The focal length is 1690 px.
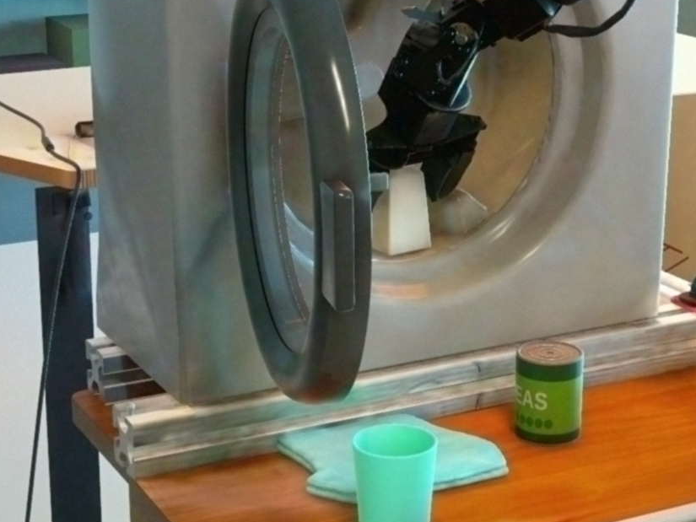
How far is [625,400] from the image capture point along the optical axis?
3.937 ft

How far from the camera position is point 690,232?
148.8 centimetres

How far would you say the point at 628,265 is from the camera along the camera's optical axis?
4.000 feet

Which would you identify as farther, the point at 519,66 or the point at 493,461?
the point at 519,66

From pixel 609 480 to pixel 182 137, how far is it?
1.130 feet

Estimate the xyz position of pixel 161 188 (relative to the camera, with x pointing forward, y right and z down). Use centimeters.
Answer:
(106.2, -11.7, -4.5)

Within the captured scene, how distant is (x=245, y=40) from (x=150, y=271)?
200mm

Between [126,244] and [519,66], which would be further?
[519,66]

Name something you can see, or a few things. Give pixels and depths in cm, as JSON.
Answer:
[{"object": "green can", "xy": [538, 398], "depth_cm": 111.2}, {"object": "turquoise cup", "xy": [402, 519], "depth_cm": 96.1}, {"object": "grey washing machine door", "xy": [285, 231], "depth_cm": 97.5}]

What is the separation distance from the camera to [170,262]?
1065 mm

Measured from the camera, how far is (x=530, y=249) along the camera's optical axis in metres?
1.18

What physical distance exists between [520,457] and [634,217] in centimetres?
21.2

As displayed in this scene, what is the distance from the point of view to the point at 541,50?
3.948 feet

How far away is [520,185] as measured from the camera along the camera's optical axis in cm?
120.9

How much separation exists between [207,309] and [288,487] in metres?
0.12

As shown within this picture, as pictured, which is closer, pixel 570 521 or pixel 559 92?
pixel 570 521

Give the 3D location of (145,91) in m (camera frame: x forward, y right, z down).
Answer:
(1.064, -0.127, -0.107)

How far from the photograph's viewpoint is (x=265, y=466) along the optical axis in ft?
3.59
